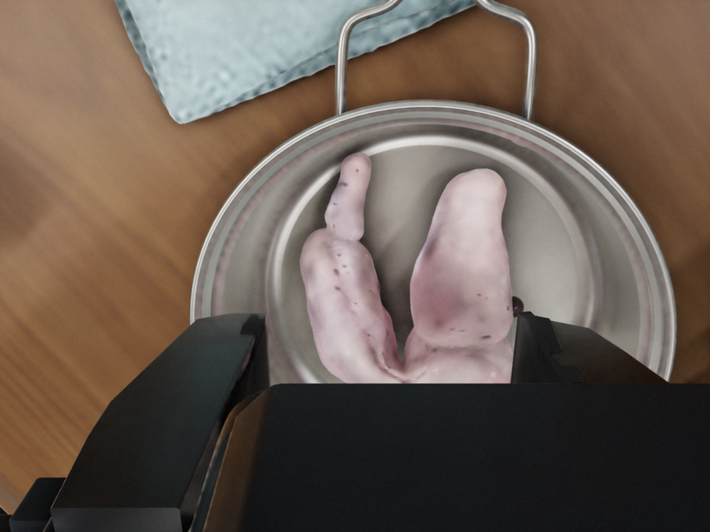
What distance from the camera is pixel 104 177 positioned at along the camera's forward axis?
17.1cm

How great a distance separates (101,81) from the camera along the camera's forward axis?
0.534 feet

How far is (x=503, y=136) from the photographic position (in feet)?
0.417

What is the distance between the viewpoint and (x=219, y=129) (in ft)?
0.534

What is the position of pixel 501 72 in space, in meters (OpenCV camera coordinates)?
(0.033, -0.044, 0.149)

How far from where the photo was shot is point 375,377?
6.00 inches

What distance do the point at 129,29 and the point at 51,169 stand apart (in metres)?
0.045

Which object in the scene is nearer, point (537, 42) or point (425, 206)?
point (537, 42)

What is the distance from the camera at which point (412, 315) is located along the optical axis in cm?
14.7

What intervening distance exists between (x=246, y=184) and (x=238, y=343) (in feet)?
0.184

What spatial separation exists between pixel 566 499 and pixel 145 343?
0.575 ft

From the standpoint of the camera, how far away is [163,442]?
0.207ft

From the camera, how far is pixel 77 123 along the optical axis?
0.549 feet

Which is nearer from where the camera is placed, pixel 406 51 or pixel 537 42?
pixel 537 42

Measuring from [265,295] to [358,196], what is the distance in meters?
0.040

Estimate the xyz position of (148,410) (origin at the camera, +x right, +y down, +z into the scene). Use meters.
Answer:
(-0.022, 0.015, 0.068)

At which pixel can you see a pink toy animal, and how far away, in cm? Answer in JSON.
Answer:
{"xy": [354, 349], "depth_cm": 15.3}

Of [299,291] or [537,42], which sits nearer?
[537,42]
